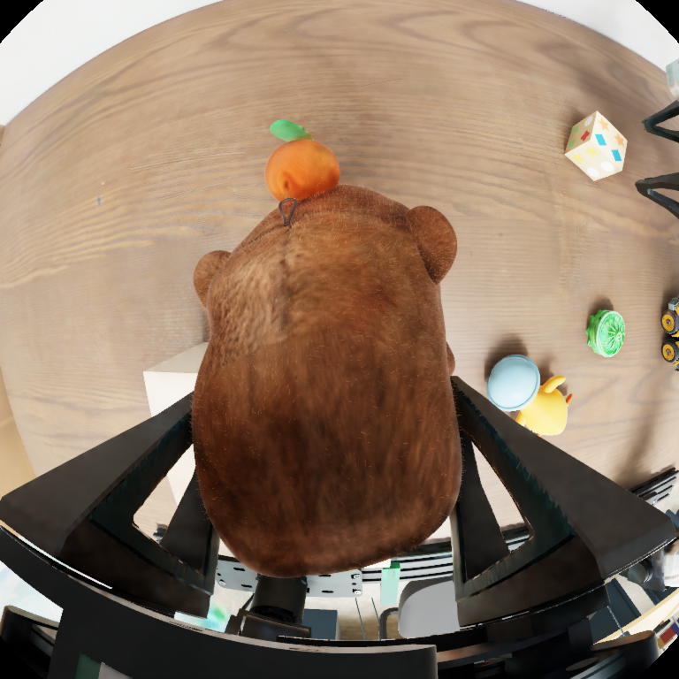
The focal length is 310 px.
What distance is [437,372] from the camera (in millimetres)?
66

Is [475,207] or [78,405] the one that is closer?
[475,207]

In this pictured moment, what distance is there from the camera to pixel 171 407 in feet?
0.23

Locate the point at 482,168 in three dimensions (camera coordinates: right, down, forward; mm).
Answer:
(138, -165, 246)

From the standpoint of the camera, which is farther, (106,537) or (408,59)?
(408,59)

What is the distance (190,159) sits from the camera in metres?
0.26

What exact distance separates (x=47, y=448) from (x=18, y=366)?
15.0cm

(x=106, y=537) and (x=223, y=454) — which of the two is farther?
(x=223, y=454)

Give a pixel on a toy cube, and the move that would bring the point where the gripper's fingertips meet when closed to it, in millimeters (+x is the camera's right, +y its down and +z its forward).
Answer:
(593, 145), offset (249, -207, 88)

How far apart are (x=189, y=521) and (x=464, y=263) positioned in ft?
0.92

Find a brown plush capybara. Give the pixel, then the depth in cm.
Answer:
(310, 422), 5.5 cm

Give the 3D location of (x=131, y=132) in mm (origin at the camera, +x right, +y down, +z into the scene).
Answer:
(-246, -245, 250)

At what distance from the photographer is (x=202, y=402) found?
0.195 ft

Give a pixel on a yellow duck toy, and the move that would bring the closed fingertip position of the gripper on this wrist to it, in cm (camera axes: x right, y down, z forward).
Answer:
[514,374], offset (15.2, 1.4, 13.9)

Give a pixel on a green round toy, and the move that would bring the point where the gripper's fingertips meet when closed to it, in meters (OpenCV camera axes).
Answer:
(613, 329), offset (0.289, -0.027, 0.138)

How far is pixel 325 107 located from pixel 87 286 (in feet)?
1.10

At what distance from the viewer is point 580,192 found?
24.1 centimetres

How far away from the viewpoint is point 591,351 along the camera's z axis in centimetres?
27.3

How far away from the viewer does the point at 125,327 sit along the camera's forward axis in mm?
294

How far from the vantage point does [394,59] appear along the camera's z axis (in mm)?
226

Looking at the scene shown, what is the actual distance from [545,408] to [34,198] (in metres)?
0.71
